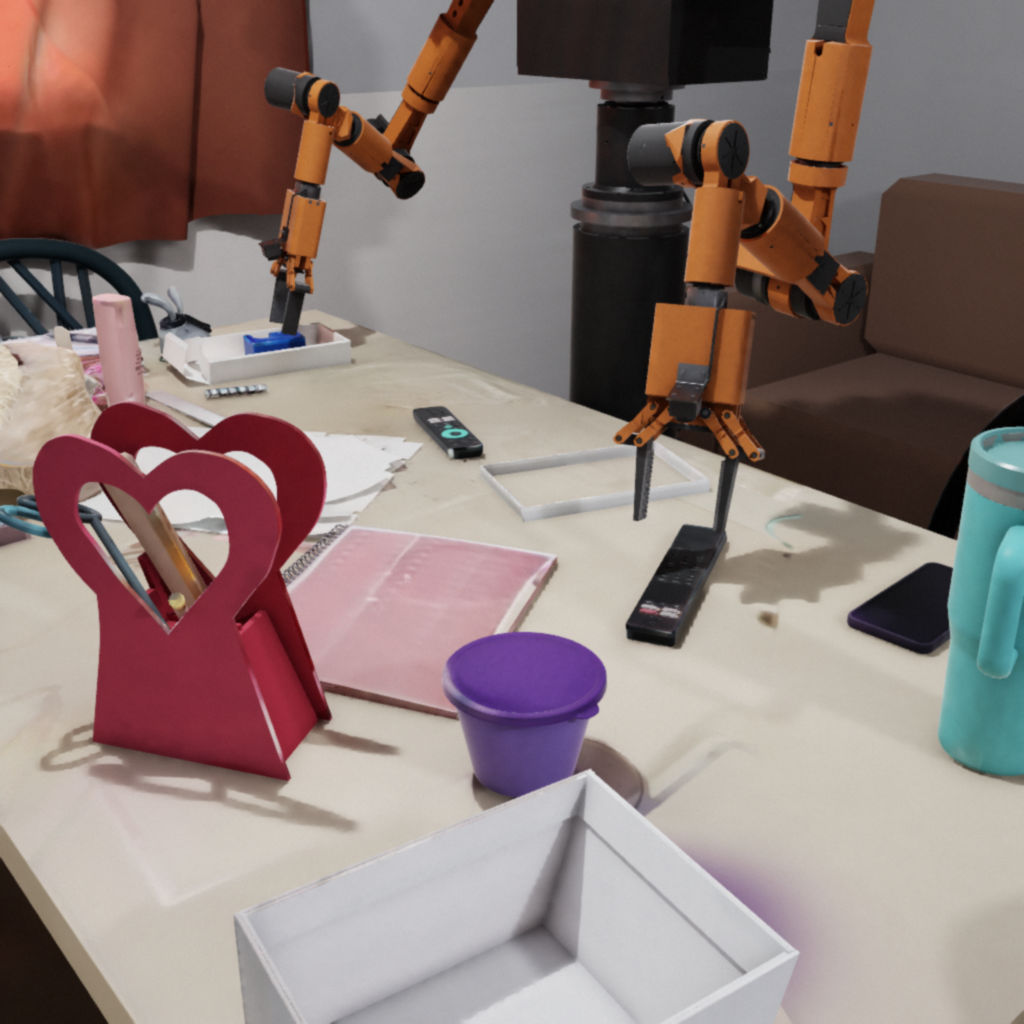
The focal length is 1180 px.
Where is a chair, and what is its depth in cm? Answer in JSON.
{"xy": [106, 270], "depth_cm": 208.7}
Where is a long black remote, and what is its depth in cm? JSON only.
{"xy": [663, 591], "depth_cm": 106.0}
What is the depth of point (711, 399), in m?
1.027
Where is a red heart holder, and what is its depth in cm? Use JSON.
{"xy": [242, 720], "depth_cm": 81.7}
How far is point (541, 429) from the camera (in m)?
1.502
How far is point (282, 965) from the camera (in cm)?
59.8
